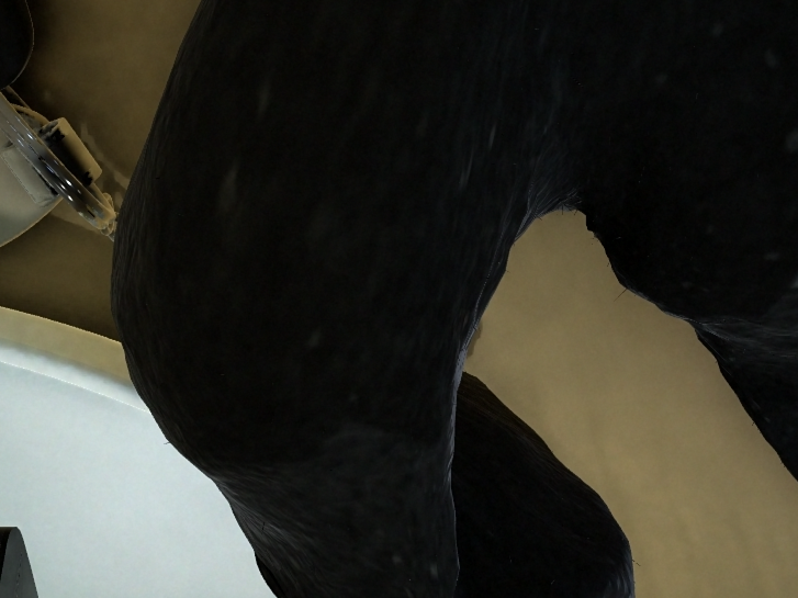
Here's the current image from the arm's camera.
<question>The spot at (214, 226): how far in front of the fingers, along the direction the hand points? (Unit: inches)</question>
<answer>Around 0.3 inches</answer>
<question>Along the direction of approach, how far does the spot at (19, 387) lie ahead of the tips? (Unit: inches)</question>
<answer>Around 2.6 inches</answer>
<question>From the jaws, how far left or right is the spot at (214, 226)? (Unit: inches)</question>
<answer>Left: 0.8 inches</answer>
